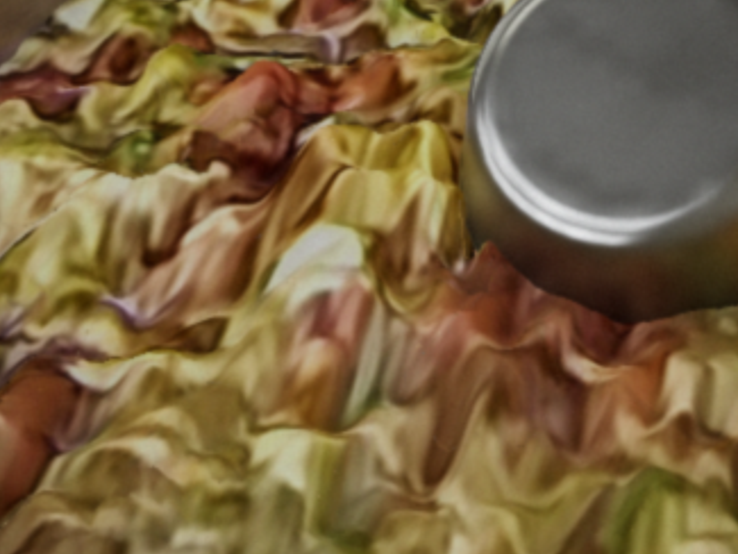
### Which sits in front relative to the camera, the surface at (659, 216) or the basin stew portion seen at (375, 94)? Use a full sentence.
The surface at (659, 216) and the basin stew portion seen at (375, 94) differ in depth, and the closer of them is the surface at (659, 216).

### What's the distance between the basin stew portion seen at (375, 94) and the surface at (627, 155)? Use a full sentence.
The real-world distance between the basin stew portion seen at (375, 94) and the surface at (627, 155) is approximately 15.9 centimetres.

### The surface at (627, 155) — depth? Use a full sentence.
The surface at (627, 155) lies at roughly 91.2 centimetres from the camera.

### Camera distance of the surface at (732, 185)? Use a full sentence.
In camera coordinates, the surface at (732, 185) has a depth of 90.3 centimetres.

